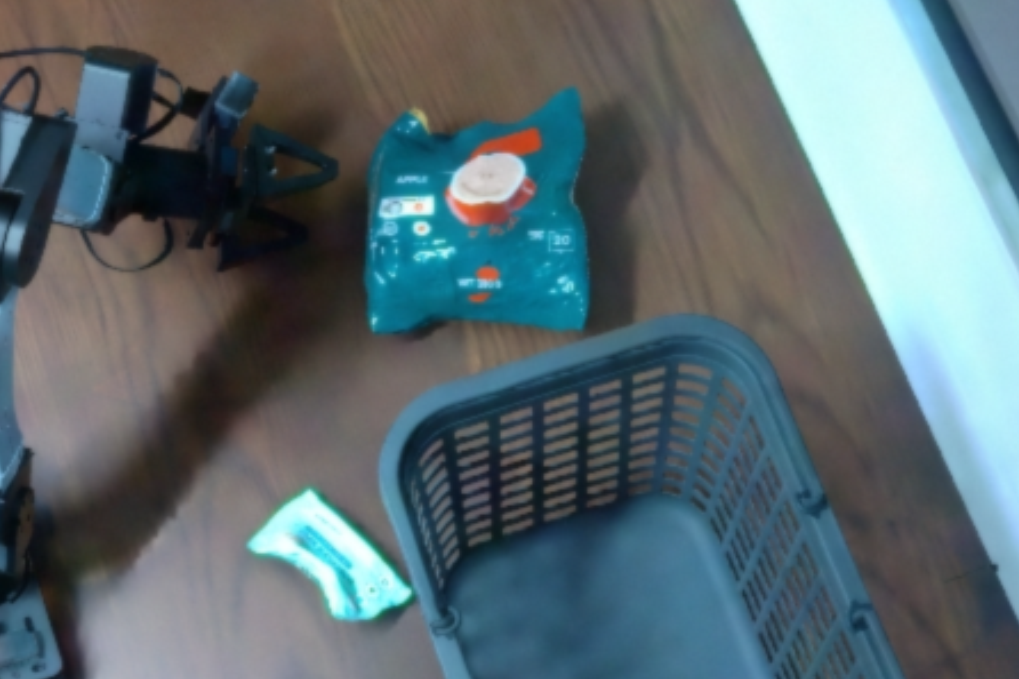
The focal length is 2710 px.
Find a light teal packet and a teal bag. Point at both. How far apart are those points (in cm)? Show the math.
Light teal packet: pixel (323, 554), depth ≈ 216.4 cm
Teal bag: pixel (519, 236), depth ≈ 225.3 cm
Offset across the image ≈ 29.6 cm
Depth offset = 225.3 - 216.4 = 8.9 cm
Straight-line distance = sqrt(offset across the image^2 + depth offset^2) = sqrt(29.6^2 + 8.9^2) = 30.9 cm
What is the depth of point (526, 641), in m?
2.149
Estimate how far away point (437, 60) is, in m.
2.411
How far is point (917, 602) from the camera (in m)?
2.230
